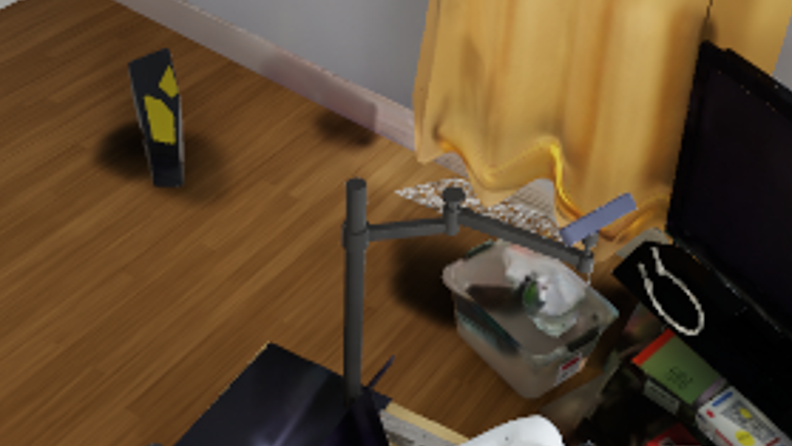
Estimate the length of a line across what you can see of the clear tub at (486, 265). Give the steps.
Physical span ~ 49.0 cm
Edges: (463, 256), (584, 365)
Span in pixels = sqrt((584 - 463)**2 + (365 - 256)**2) = 163 px
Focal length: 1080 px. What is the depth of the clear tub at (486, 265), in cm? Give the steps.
Depth = focal length * physical span / span in pixels = 1080 * 49.0 / 163 = 324.7 cm
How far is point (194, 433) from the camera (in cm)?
211.2
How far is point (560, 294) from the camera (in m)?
3.253
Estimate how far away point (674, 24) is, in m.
2.827
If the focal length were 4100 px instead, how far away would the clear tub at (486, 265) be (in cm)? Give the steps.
Depth = focal length * physical span / span in pixels = 4100 * 49.0 / 163 = 1232.5 cm
